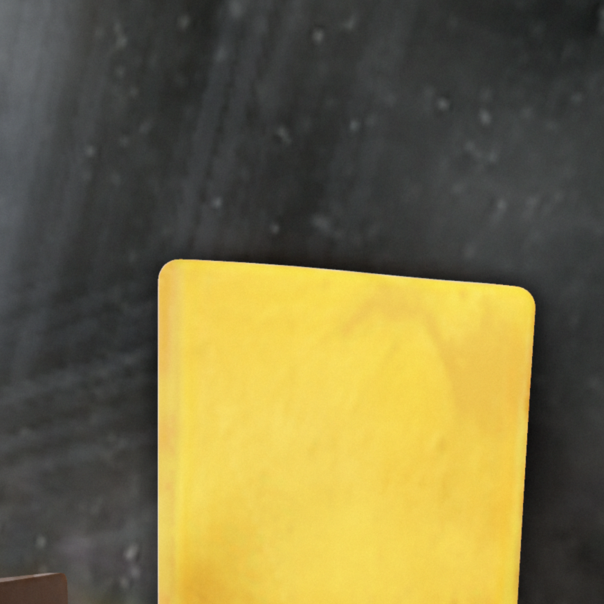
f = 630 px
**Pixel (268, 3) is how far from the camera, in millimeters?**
Looks like 133 mm.

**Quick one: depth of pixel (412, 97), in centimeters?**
I'd say 13.4 cm.

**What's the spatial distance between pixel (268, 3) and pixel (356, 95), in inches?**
I'd say 1.0 in.

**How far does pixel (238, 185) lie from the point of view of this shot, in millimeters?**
About 135 mm from the camera.

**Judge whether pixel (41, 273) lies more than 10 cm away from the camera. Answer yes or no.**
Yes.

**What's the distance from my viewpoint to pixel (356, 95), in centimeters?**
Around 13.4 cm.

